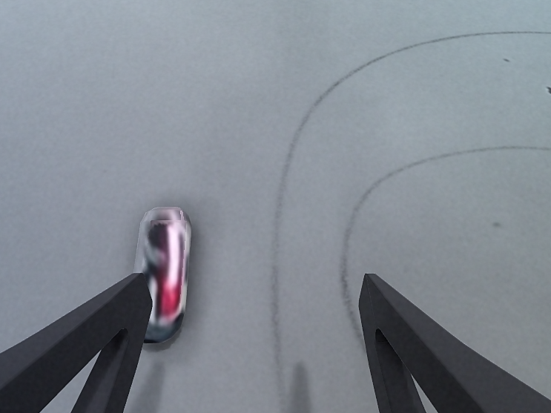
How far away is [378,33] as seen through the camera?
0.738 feet

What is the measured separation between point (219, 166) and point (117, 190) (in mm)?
63

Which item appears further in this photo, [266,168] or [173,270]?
[266,168]

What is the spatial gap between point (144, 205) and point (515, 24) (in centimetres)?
31.1

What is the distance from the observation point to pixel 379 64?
21.4 centimetres

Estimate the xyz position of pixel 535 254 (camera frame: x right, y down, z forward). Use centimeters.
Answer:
(14.7, 2.7, 16.4)

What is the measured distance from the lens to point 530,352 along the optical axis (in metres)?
0.146

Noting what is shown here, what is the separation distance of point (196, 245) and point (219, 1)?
0.669ft

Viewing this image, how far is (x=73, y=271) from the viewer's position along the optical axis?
158mm

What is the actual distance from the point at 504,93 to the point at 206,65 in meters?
0.215

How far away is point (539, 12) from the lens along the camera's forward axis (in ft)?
0.772

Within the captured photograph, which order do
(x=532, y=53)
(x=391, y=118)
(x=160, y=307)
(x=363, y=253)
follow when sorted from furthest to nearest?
1. (x=532, y=53)
2. (x=391, y=118)
3. (x=363, y=253)
4. (x=160, y=307)

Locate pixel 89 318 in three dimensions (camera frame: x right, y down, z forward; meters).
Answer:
(-0.039, 0.023, 0.060)

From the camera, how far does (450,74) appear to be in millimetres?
211

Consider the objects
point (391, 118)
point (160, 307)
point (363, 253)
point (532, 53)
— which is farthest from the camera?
point (532, 53)

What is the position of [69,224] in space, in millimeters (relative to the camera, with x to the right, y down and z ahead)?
(-120, 10, 168)

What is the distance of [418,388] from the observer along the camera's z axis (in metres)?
0.140

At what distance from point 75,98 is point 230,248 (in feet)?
0.505

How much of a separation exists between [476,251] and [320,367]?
10.8cm

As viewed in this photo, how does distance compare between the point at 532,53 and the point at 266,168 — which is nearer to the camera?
the point at 266,168

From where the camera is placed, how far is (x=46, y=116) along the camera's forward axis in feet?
0.638

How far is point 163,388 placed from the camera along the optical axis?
13.9cm

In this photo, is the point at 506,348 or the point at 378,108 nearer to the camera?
the point at 506,348
